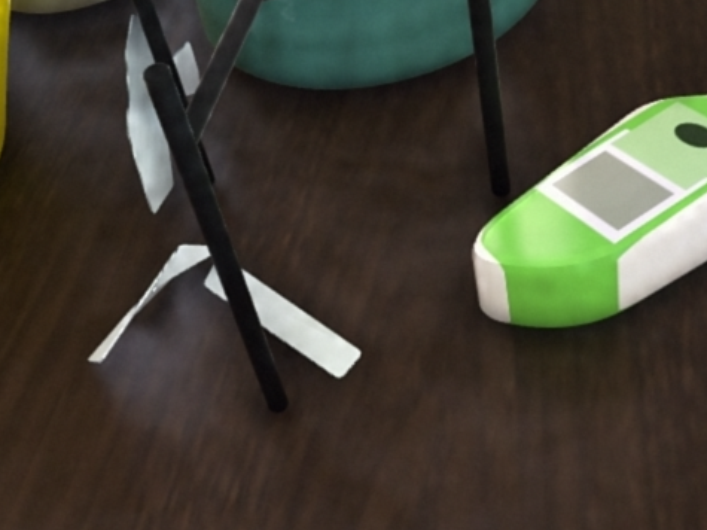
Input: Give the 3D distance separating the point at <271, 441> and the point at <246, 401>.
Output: 1.6 cm.
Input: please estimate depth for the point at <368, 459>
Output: 27.6 cm.
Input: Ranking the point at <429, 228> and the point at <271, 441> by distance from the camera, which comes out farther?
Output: The point at <429, 228>.
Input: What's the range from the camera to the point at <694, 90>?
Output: 34.9 cm.
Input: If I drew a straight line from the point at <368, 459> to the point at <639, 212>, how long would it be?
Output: 9.2 cm.
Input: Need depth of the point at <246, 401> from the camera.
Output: 29.4 cm.
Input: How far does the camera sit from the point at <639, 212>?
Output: 28.2 cm.
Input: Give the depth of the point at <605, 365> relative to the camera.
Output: 28.4 cm.
